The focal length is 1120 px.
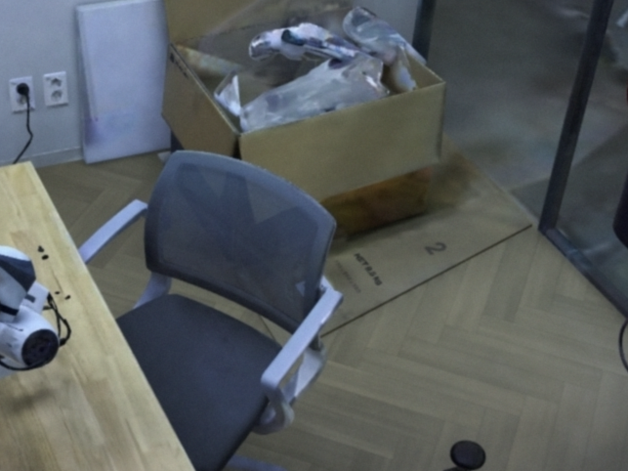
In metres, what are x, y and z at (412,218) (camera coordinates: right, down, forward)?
(0.331, -0.057, 3.762)

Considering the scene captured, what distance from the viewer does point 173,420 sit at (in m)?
2.384

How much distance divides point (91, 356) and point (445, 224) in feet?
5.906

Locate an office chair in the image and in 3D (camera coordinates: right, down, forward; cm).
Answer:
(217, 211), at (-21.9, -5.4, 254.2)

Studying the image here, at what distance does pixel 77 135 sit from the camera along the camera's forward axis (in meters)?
3.854

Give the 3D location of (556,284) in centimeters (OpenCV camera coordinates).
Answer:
(76.9, 15.7, 355.7)

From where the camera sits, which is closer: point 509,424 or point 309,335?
point 309,335

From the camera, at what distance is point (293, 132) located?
3.259 m

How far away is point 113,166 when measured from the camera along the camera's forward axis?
12.765 feet

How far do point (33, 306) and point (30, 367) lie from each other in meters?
0.170

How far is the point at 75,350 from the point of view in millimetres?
2213

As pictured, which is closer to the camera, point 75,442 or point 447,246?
point 75,442

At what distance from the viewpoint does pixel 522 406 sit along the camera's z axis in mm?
3125

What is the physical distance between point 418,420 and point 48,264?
1.156 metres

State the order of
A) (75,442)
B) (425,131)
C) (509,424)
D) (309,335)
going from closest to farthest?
(75,442) < (309,335) < (509,424) < (425,131)

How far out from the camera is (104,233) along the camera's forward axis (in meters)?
2.547

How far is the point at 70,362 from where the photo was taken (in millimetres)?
2186

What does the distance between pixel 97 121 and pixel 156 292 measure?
123.1cm
